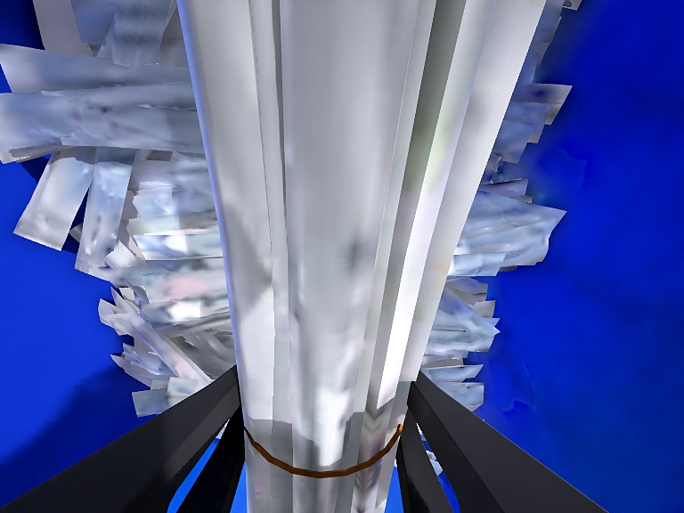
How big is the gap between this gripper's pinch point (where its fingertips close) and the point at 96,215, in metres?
0.179

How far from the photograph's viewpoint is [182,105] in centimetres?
12.3

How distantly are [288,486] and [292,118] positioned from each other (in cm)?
10.6

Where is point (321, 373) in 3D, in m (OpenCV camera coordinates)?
(-0.004, 0.026, 0.055)

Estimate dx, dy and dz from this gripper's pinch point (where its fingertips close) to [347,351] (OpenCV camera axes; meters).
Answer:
(0.008, -0.023, -0.055)

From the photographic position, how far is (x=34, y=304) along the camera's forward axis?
17.0 cm

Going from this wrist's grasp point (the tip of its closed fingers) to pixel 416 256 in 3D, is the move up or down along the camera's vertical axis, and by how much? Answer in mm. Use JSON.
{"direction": "up", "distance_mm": 45}

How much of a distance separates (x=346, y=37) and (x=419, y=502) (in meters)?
0.112

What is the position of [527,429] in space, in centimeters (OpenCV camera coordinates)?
(15.4, 14.4, 20.3)

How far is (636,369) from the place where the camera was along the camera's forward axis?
5.31 inches

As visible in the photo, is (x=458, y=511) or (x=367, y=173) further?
(x=458, y=511)

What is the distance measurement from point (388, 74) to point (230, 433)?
0.110 metres

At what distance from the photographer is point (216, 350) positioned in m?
0.219

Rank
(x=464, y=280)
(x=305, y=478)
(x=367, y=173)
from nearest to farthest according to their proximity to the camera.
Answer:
1. (x=367, y=173)
2. (x=305, y=478)
3. (x=464, y=280)

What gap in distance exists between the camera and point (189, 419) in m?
0.058

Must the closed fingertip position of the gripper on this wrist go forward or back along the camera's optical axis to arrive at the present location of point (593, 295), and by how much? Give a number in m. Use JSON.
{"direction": "forward", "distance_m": 0.046}

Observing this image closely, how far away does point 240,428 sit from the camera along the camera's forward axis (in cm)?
8.6

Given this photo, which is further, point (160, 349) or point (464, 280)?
point (464, 280)

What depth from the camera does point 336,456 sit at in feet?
0.230

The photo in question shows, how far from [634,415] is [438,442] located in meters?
0.166

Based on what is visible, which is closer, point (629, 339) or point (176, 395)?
point (629, 339)

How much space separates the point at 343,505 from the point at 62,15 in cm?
31.5

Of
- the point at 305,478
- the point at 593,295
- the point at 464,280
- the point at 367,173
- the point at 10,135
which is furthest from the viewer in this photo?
the point at 464,280

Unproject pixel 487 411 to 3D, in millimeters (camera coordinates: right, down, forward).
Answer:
(148, 158, 248)

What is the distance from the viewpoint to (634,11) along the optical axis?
0.443ft

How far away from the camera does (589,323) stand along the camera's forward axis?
0.517 ft

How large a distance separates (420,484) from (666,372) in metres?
0.148
